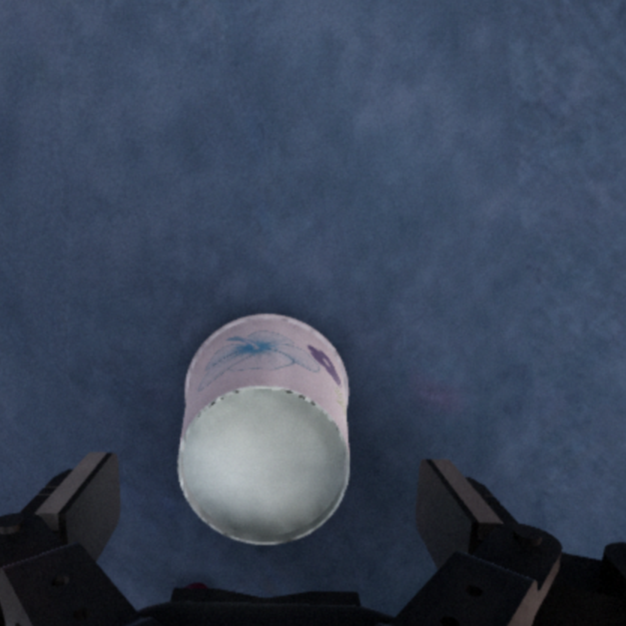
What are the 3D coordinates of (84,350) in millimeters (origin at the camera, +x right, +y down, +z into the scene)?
(-103, 17, 220)

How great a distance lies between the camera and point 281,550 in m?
0.24

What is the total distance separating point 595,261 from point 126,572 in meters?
0.26

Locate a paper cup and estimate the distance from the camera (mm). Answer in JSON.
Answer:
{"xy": [293, 383], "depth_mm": 153}

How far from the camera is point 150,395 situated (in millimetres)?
225

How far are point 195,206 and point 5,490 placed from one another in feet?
0.54

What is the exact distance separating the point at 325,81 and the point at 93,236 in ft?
0.37

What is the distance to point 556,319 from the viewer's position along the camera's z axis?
0.775 feet

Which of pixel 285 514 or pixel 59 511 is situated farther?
pixel 285 514

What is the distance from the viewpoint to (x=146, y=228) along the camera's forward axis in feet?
0.71

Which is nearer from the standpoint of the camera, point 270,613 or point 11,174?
point 270,613

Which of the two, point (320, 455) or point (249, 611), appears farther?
point (320, 455)

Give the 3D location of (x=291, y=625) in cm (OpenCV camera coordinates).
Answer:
(-0.3, 4.7, 7.1)

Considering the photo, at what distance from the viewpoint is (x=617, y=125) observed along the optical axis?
22.9 cm

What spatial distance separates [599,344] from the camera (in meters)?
0.24

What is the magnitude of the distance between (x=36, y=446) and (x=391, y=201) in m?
0.20

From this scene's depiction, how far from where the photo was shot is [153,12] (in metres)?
0.21

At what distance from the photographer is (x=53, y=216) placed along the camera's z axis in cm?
21.3
